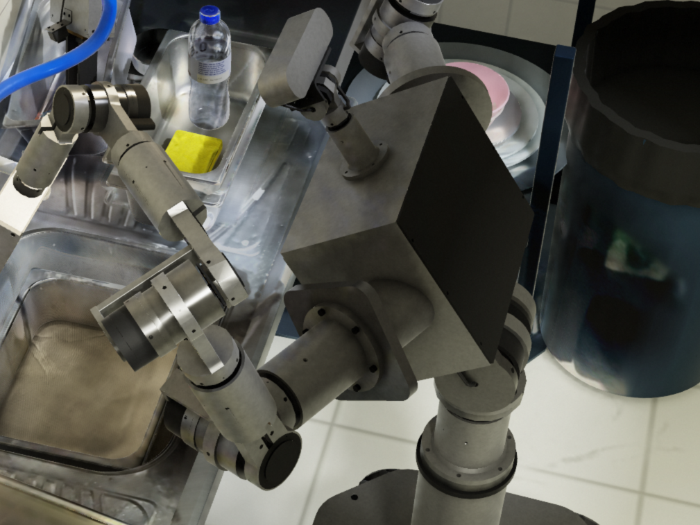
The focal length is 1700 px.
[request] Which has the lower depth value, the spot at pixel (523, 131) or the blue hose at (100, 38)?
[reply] the blue hose at (100, 38)
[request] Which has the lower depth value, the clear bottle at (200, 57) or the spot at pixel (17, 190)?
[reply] the spot at pixel (17, 190)
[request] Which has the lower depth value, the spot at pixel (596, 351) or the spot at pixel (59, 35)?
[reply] the spot at pixel (59, 35)
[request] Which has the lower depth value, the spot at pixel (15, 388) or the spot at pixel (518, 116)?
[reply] the spot at pixel (15, 388)
